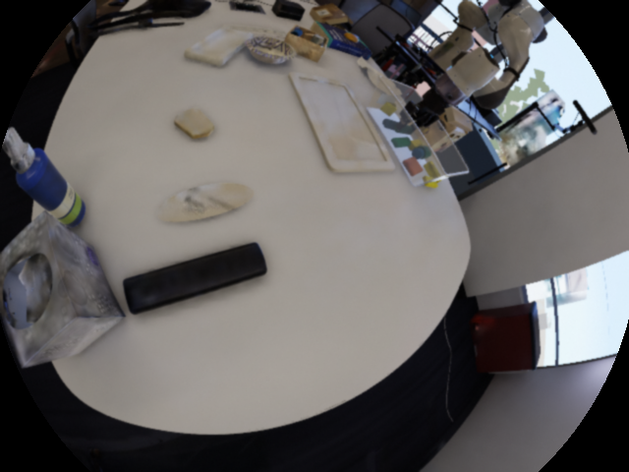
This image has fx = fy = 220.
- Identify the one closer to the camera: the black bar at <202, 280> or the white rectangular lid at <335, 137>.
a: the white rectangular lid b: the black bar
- b
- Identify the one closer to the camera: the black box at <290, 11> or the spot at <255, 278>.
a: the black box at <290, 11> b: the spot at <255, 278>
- b
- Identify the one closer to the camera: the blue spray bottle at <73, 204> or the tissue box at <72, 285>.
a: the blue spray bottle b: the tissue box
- b
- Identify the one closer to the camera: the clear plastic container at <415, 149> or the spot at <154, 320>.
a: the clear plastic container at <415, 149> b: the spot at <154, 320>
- b
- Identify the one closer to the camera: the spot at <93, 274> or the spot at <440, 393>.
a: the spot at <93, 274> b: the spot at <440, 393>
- a
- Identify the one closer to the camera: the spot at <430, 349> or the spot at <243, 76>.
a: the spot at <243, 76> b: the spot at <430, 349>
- a
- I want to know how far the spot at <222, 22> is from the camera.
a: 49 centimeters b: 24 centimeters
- a
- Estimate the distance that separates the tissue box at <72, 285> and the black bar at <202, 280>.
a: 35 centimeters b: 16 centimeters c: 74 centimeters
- b
